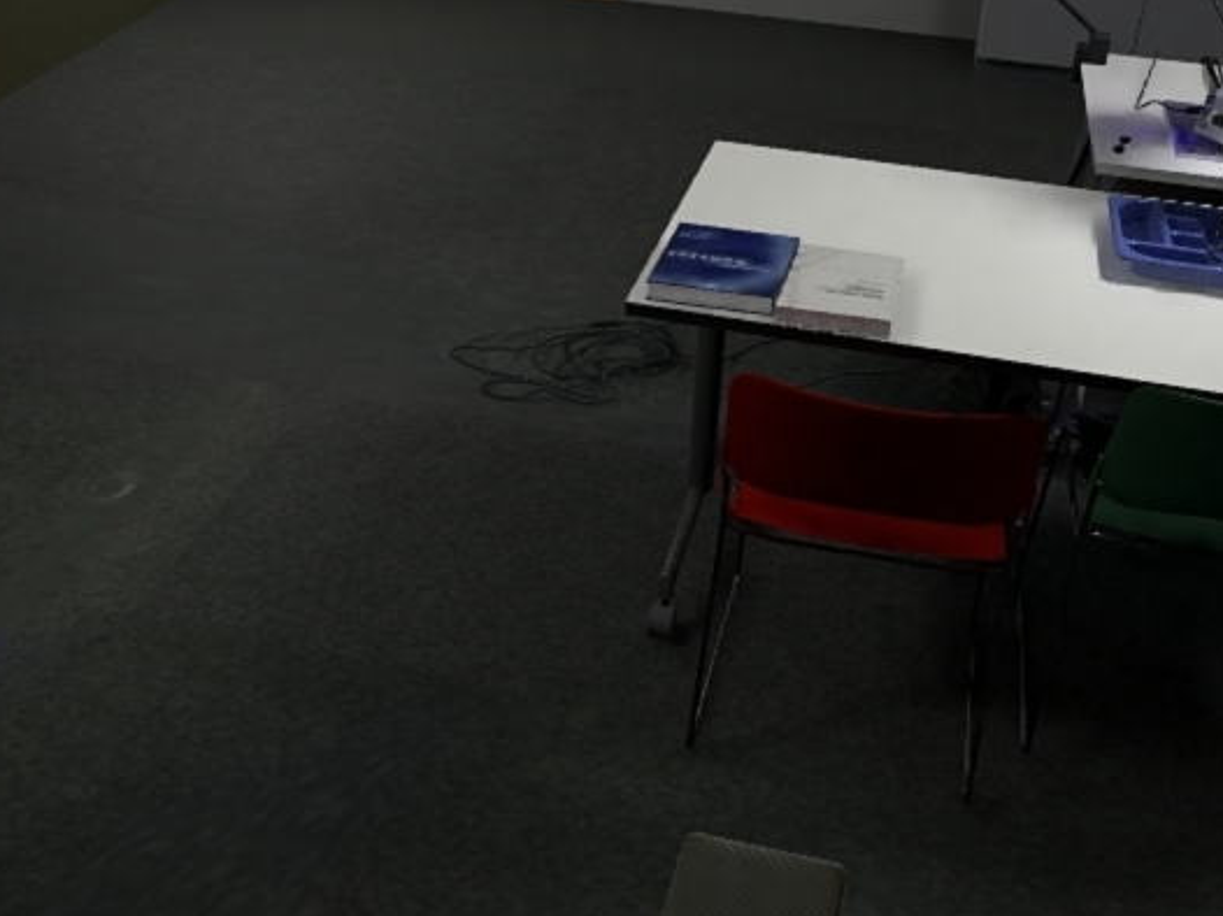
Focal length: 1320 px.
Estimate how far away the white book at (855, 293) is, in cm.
213.3
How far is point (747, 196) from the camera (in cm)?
252.1
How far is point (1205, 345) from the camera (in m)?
2.125
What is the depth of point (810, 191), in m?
2.555
